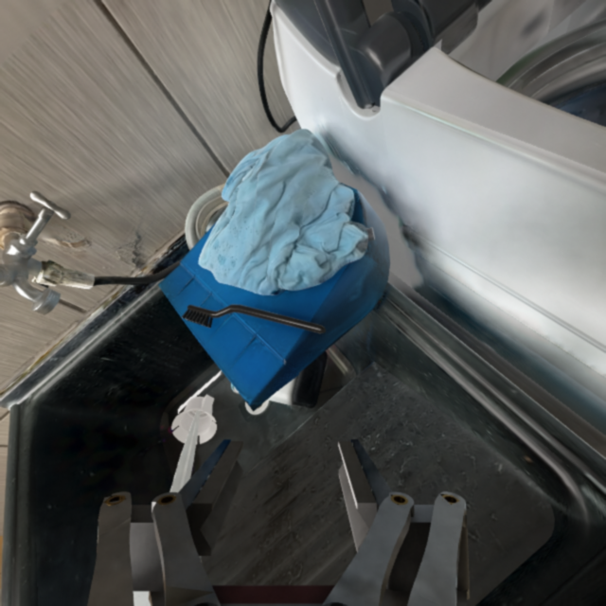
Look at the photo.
[request] I'm trying to aim at the light blue cloth located at column 261, row 240 — tell me the sideways and up/down shift.
[reply] 3.1 centimetres to the left, then 15.4 centimetres up
[request] Lining up with the silver wall tap located at column 21, row 253 — what's the left/right and up/down move for the gripper?
[reply] 27.8 centimetres to the left, then 15.0 centimetres up
[request] Compute the distance along the gripper's forward axis from the finger tips to the silver valve handle located at column 37, row 198.
[reply] 10.1 centimetres
[request] How far ahead of your fingertips is the long-handled plastic strainer located at column 182, row 472, counting only the way the gripper faces?
[reply] 30.6 centimetres
[request] Please report the left/right offset of the long-handled plastic strainer located at column 182, row 472 from the gripper.
[reply] 18.5 centimetres to the left
[request] Is the gripper currently to the right of the black cleaning brush located at column 197, row 318, so that it must move left?
[reply] yes
